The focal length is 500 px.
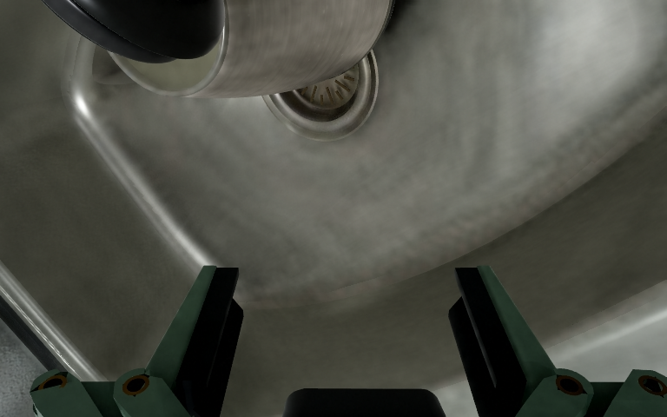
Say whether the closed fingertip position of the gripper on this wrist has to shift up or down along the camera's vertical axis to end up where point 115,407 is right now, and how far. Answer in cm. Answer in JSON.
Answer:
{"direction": "down", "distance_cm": 2.3}

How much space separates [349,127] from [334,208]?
0.086 meters

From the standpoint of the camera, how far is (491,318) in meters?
0.146

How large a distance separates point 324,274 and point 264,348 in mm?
98

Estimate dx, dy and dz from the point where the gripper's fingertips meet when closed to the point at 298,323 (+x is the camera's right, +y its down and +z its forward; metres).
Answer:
(-0.041, 0.095, 0.327)

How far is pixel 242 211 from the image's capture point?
551 millimetres

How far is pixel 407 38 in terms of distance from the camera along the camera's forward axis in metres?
0.397

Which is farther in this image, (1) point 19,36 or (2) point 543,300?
(1) point 19,36

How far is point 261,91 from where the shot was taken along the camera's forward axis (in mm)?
306

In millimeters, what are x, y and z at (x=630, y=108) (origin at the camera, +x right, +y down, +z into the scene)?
(203, -68, 339)

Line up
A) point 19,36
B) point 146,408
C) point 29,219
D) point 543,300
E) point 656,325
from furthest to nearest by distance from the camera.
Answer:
point 29,219
point 19,36
point 543,300
point 656,325
point 146,408

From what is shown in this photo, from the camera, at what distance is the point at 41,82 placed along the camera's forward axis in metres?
0.519

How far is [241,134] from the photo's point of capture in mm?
510

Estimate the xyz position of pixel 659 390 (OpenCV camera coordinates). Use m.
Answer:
(0.077, 0.043, 0.117)

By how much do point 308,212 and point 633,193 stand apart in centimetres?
30.1

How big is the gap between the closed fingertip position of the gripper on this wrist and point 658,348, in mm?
150

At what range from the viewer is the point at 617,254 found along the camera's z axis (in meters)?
0.258

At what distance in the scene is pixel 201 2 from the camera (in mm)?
184

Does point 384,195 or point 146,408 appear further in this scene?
point 384,195

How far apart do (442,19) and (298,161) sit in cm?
19.4

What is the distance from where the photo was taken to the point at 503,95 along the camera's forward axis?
380 millimetres

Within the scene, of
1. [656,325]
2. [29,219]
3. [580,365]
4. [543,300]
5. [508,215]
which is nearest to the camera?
[656,325]

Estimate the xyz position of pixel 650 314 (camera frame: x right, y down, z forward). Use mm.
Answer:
(138, 46, 217)

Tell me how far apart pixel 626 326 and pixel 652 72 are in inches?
7.50

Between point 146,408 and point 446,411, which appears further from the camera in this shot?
point 446,411

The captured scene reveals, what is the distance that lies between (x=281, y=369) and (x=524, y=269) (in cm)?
23.3

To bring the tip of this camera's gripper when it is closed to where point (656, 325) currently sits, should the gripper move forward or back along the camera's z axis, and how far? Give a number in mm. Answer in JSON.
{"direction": "forward", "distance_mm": 33}
